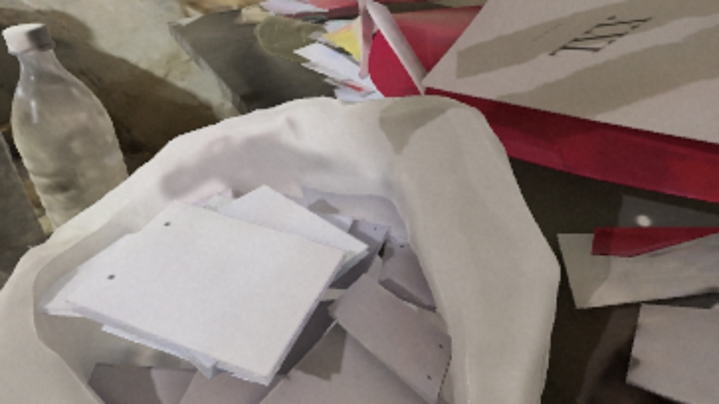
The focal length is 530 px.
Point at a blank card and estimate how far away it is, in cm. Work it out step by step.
Position in the image: (428, 355)
Endpoints: (378, 360), (419, 314)
Size in the image = √((419 - 378)² + (360 - 314)²) = 62 px
True size ≈ 3.1 cm
Depth = focal length · true size / size in the image = 530 · 3.1 / 62 = 26.5 cm
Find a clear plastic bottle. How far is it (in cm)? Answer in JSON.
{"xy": [0, 210], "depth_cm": 43.8}
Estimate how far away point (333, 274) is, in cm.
28.2
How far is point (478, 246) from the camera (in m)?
0.240
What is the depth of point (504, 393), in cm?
20.4
